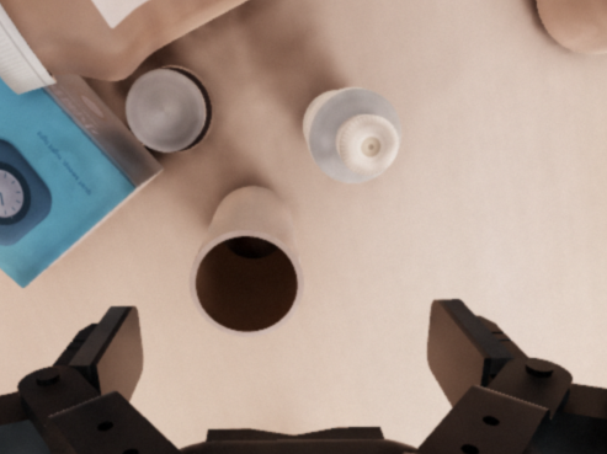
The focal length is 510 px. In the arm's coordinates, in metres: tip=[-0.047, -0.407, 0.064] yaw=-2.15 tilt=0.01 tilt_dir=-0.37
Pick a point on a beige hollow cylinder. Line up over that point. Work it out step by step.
Beige hollow cylinder: at (251, 212)
Going straight down, the gripper lands at: (275, 218)
Offset right in the image ~ -0.011 m
Offset up in the image ~ 0.019 m
Image right, in the arm's axes = (cos(yaw), sin(yaw)) = (cos(-2.15), sin(-2.15)) = (-0.547, -0.837)
Image up, in the arm's axes = (-sin(yaw), cos(yaw)) = (0.837, -0.547)
Move = offset right * image right + offset up * image up = -0.011 * (-0.547, -0.837) + 0.019 * (0.837, -0.547) = (0.022, -0.001) m
Goal = tip + move = (-0.047, -0.407) + (0.022, -0.001) = (-0.025, -0.408) m
Length of the move = sqrt(0.022**2 + (-0.001)**2) = 0.022 m
Already lined up (within 0.02 m)? 0.022 >= 0.02, so no
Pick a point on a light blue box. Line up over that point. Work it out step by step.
Light blue box: at (33, 185)
Going straight down, the gripper lands at: (275, 218)
Offset right in the image ~ -0.105 m
Offset up in the image ~ 0.033 m
Image right, in the arm's axes = (cos(yaw), sin(yaw)) = (cos(-2.15), sin(-2.15)) = (-0.547, -0.837)
Image up, in the arm's axes = (-sin(yaw), cos(yaw)) = (0.837, -0.547)
Move = offset right * image right + offset up * image up = -0.105 * (-0.547, -0.837) + 0.033 * (0.837, -0.547) = (0.085, 0.070) m
Goal = tip + move = (-0.047, -0.407) + (0.085, 0.070) = (0.038, -0.337) m
Length of the move = sqrt(0.085**2 + 0.070**2) = 0.110 m
Already lined up (within 0.02 m)? 0.110 >= 0.02, so no
